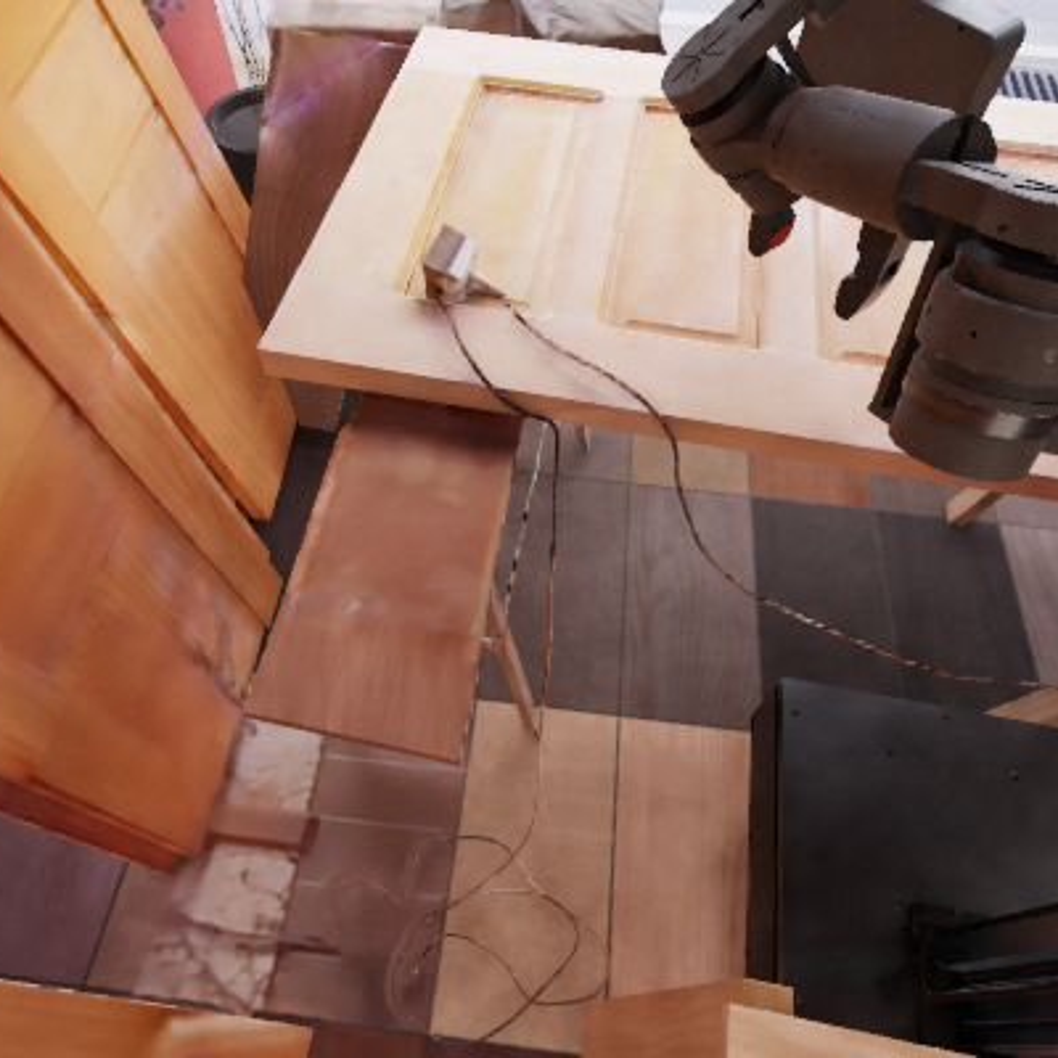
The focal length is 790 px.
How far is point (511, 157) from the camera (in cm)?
119.7
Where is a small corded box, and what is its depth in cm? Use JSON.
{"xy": [450, 281], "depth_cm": 98.7}
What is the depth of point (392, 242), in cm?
106.4
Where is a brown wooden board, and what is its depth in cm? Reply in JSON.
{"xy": [411, 654], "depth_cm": 78.8}
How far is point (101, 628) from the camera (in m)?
1.22
